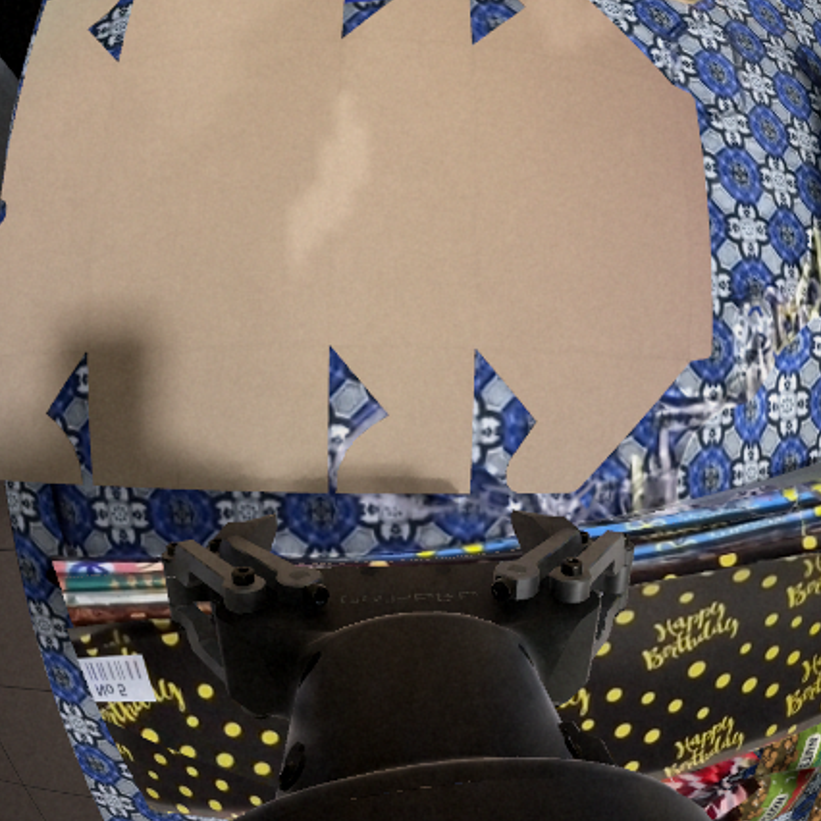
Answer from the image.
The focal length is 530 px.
Query: vertical offset, wrist-cam image, gripper line to pixel 397,89
(Unit: cm)
Result: 21.2 centimetres up
Query: How should the jaws travel relative to themselves to get to pixel 671,322, in cm?
Result: 15.5 centimetres to the right; 9.0 centimetres up; 3.4 centimetres forward
Query: Along the gripper's pointing direction, would pixel 345,158 lie beyond a 7 centimetres advance? Write 1 for yes and 0 for no.
Result: 0
Query: Depth to pixel 397,89, please. (Unit: cm)
Result: 23.4 centimetres
Query: Give the lateral move that would center the gripper on pixel 345,158. (Unit: cm)
Result: 2.2 centimetres to the left
